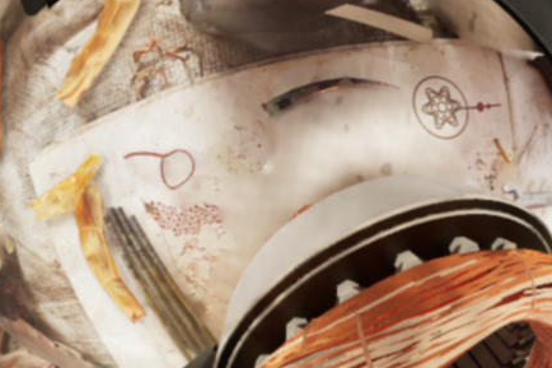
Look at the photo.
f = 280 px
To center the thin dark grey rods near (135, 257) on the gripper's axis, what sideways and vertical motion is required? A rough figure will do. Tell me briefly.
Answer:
8 cm left and 1 cm up, roughly.
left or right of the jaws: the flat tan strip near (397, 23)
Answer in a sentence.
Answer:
It's right for the flat tan strip near (397, 23).
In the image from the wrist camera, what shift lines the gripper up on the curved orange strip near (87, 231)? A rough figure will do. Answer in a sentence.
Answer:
Move 11 cm left and 3 cm up.
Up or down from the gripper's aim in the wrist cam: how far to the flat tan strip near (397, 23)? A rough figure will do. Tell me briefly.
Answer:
Roughly 14 cm up.
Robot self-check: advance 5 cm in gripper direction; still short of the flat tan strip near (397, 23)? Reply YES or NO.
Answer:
YES.
